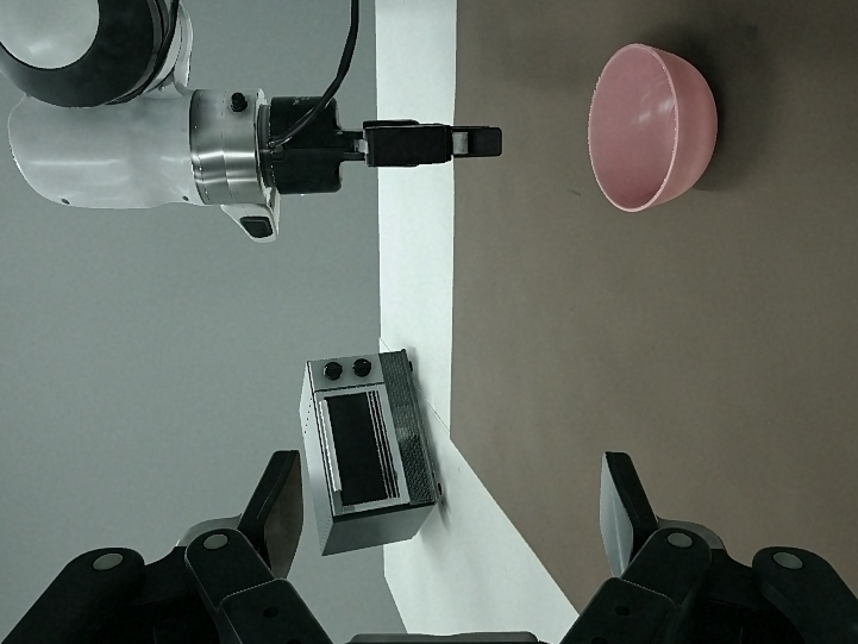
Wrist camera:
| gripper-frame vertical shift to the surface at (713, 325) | 0.08 m down |
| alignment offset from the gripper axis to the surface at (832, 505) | 0.24 m right, then 0.16 m down |
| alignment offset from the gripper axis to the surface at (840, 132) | 0.23 m right, then 0.07 m up |
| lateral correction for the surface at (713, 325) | right |
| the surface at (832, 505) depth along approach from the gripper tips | 0.24 m |
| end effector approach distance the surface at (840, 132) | 0.27 m |
